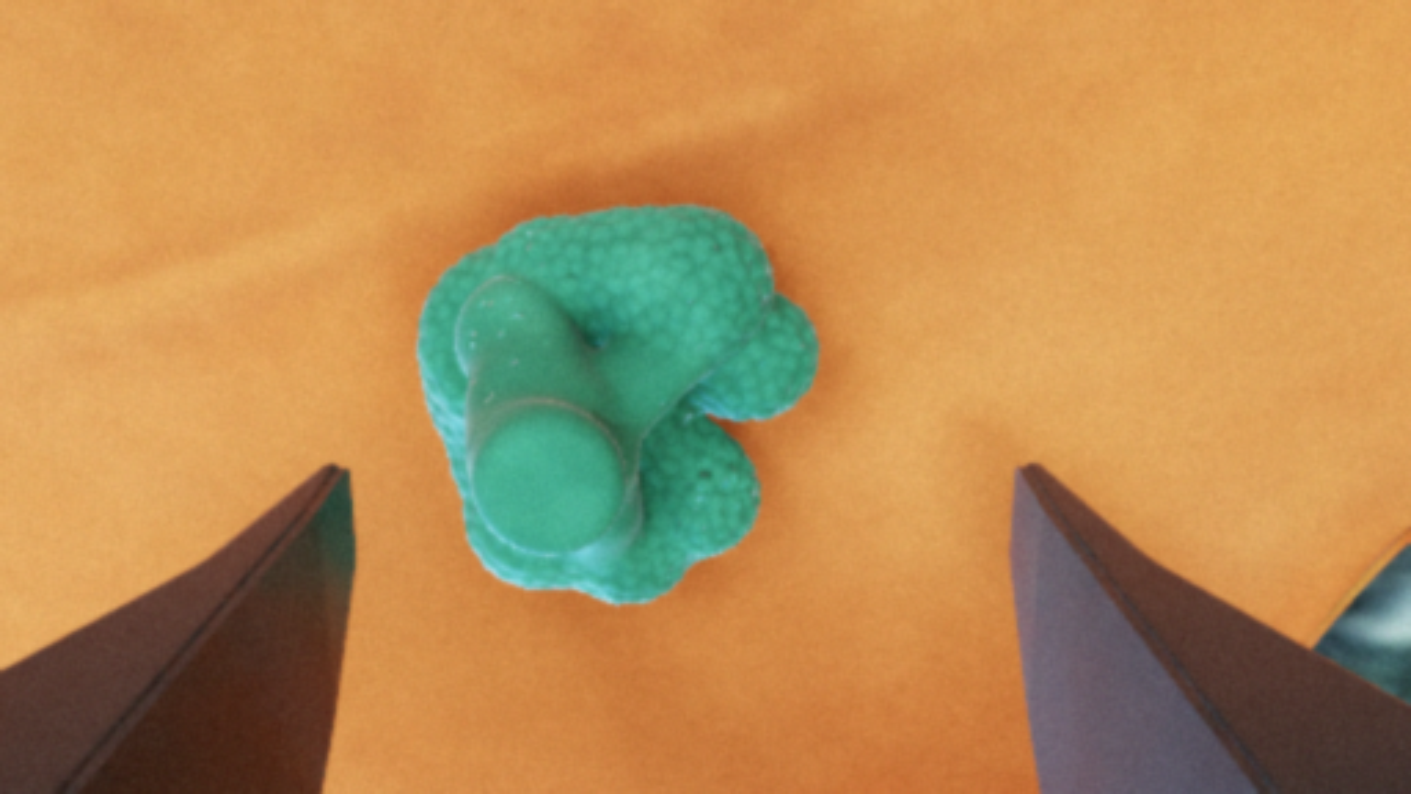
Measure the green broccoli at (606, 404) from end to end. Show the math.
True size ≈ 5.0 cm
Endpoints: (446, 454), (818, 340)
Size in the image = √((818 - 446)² + (454 - 340)²) = 389 px
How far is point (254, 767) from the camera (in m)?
0.134
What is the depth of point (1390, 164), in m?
0.195
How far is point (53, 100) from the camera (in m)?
0.181
